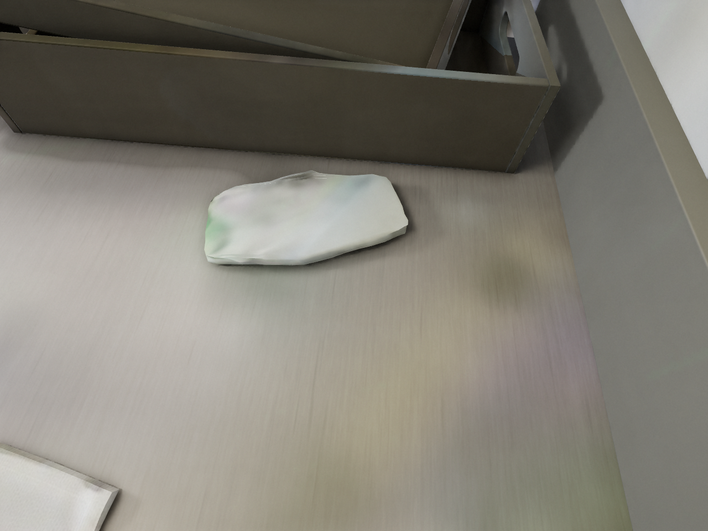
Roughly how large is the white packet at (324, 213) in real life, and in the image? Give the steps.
Physical size: about 14.7 cm
Endpoints: (205, 239), (398, 198)
Size in pixels = sqrt((398 - 205)^2 + (239 - 198)^2) = 197 px
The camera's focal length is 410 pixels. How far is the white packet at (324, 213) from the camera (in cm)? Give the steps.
Depth = focal length * physical size / size in pixels = 410 * 14.7 / 197 = 30.6 cm
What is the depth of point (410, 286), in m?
0.294
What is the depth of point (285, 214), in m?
0.308
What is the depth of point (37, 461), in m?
0.220
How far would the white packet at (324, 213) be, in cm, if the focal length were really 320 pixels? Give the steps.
Depth = focal length * physical size / size in pixels = 320 * 14.7 / 197 = 23.9 cm
